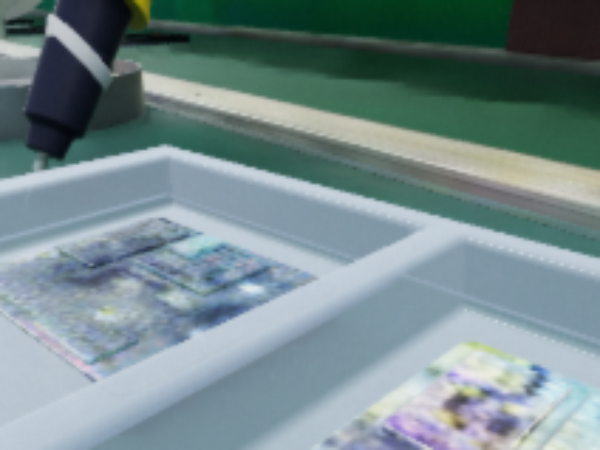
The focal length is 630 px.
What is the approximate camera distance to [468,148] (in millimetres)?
272

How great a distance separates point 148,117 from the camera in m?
0.35

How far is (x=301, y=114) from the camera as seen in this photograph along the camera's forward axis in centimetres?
33.8

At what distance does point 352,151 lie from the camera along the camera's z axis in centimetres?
27.1

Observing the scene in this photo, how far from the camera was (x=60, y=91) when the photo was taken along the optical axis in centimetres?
20.6

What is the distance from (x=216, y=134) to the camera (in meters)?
0.32

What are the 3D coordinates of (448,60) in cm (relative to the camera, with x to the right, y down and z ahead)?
(14.8, -16.4, 68.1)

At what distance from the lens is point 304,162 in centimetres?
26.8

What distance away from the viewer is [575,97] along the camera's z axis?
468 millimetres

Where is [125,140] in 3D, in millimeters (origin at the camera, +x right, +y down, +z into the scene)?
(-84, -40, 302)

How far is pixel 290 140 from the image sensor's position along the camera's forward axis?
301mm

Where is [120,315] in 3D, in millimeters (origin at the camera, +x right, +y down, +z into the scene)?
(-36, 18, 122)

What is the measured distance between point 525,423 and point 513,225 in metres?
0.12
